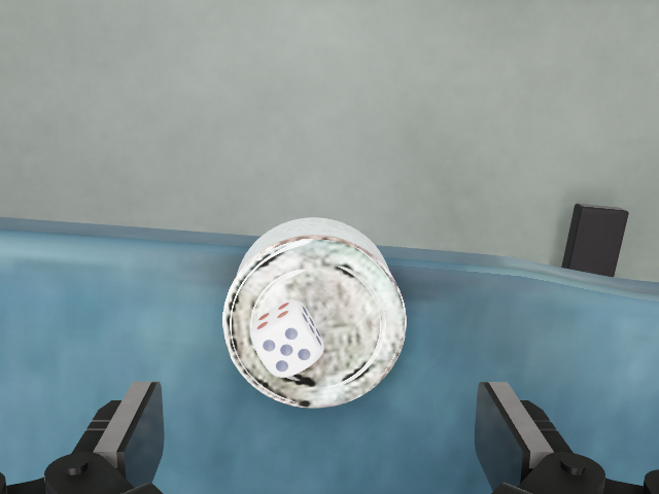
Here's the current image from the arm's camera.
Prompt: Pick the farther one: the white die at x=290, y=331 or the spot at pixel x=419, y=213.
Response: That's the spot at pixel x=419, y=213.

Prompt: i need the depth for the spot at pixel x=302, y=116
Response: Looks like 0.938 meters.

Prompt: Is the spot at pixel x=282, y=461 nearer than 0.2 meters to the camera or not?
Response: no

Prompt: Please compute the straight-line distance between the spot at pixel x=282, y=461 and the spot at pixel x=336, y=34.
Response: That's roughly 0.747 meters.

